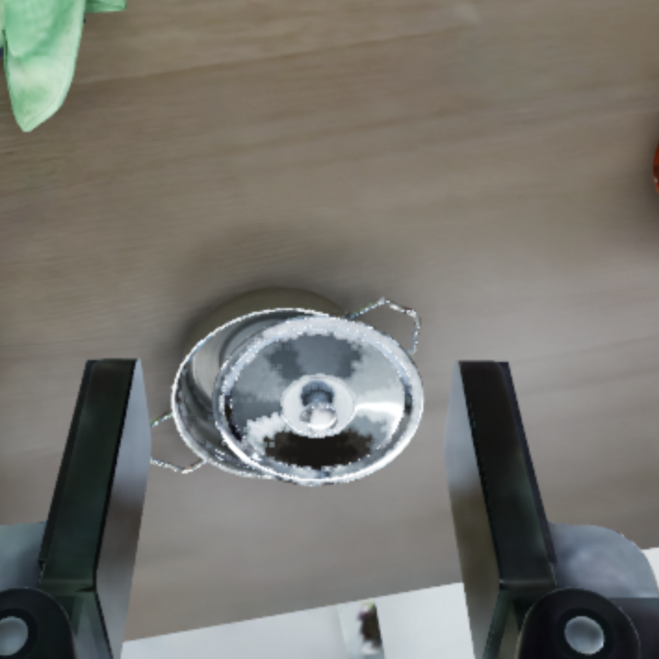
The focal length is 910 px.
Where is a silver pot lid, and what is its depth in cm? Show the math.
Position in the image: (283, 381)
Edges: (212, 400), (423, 400)
Span in pixels = 423 − 212 = 211 px
Actual span ≈ 9.7 cm
Depth = focal length × actual span ÷ span in pixels = 910 × 9.7 ÷ 211 = 41.8 cm
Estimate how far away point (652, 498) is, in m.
0.532
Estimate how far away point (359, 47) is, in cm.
36.7
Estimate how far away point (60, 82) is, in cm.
30.1
